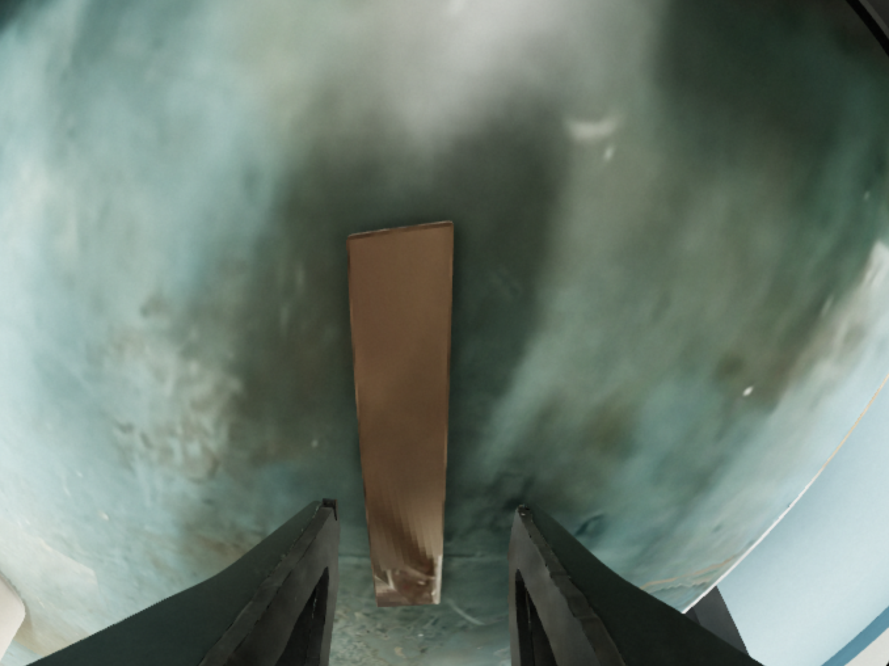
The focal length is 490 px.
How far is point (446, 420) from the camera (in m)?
0.094
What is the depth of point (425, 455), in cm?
9.8
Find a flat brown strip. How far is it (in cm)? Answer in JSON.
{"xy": [397, 342], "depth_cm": 8.7}
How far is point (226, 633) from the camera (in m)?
0.045
